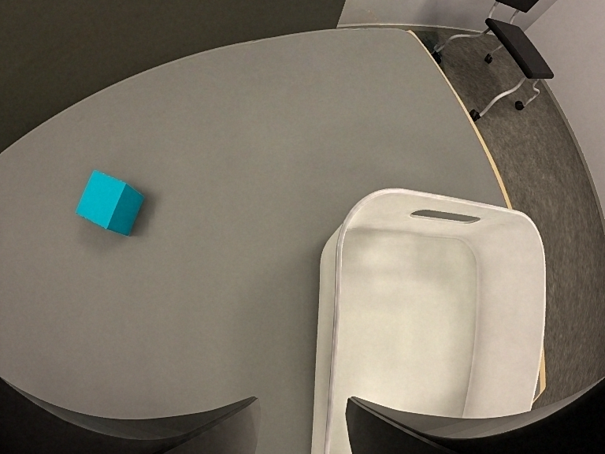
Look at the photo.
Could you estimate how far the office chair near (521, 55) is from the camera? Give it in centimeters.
88.2
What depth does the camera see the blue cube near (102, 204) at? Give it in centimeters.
17.4
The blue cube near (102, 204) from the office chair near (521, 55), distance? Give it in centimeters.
173.8
